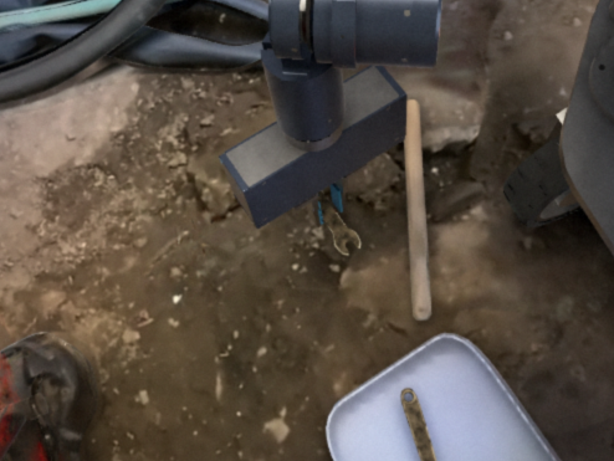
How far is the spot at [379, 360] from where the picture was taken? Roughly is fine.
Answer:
Roughly 85 cm.
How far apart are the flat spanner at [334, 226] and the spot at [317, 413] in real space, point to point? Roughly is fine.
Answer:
19 cm or so.
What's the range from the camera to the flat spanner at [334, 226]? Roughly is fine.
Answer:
Estimated at 82 cm.
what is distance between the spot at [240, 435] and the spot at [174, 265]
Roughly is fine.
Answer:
20 cm or so.
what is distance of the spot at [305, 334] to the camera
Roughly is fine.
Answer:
86 cm, roughly.
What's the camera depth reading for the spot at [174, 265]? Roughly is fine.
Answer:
89 cm from the camera.
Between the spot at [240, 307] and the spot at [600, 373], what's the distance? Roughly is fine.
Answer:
Estimated: 38 cm.
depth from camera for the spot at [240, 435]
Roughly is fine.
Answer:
83 cm.
